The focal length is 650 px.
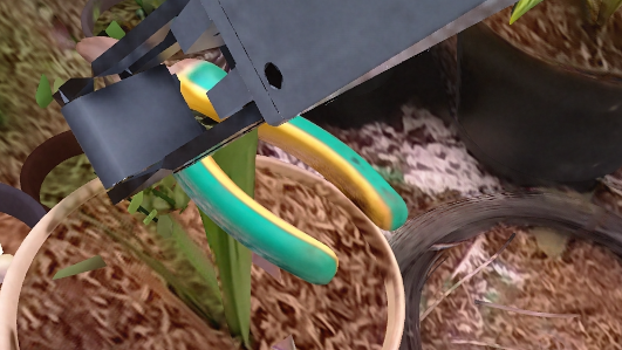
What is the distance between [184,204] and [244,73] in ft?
0.72

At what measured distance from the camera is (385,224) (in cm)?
21.4

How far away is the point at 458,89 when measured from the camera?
24.12 inches

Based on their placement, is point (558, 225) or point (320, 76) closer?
point (320, 76)

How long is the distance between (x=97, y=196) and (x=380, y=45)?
0.914ft

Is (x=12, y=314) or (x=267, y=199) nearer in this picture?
(x=12, y=314)

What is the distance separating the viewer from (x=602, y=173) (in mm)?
586

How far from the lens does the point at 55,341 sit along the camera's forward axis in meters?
0.28

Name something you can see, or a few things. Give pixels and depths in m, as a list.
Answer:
- wire coil [424, 242]: 0.510 m

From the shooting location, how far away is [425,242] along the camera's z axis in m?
0.51

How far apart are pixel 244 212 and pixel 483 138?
43.0cm

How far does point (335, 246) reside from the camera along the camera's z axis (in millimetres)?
342

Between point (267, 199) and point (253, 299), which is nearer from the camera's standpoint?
point (253, 299)

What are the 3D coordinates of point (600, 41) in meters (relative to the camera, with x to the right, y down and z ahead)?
(0.229, -0.106, 0.526)

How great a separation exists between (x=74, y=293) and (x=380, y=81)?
409mm

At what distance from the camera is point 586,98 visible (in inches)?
18.82

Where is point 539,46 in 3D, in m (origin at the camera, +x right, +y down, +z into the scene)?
(0.177, -0.100, 0.515)

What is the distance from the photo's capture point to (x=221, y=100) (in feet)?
0.47
